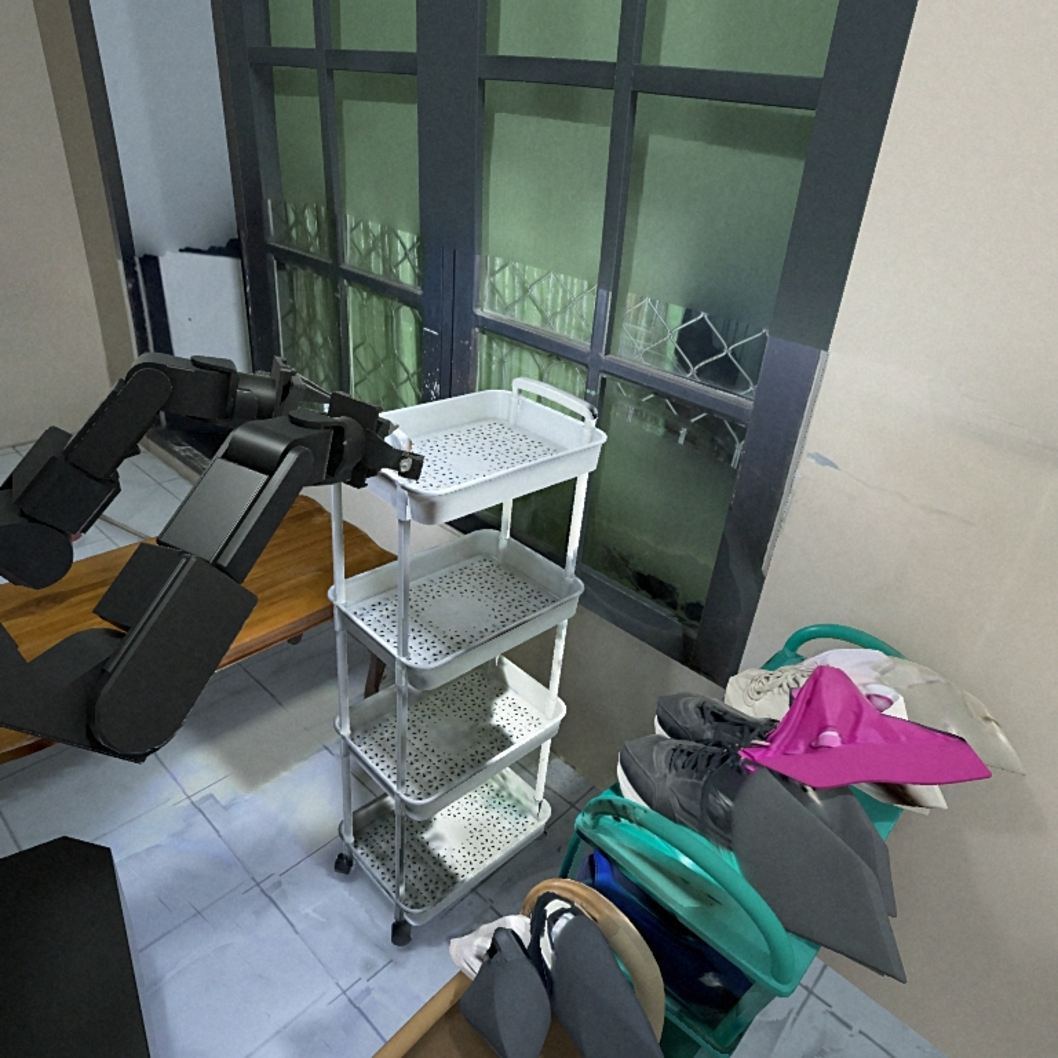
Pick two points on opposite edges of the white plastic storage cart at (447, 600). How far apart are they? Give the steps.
True size ≈ 103.2 cm
Endpoints: (396, 944), (479, 391)
Size in the image = √((479 - 396)² + (944 - 391)²) = 559 px
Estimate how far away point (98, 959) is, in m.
1.106
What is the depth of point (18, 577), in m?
0.924
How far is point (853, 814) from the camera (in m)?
0.870
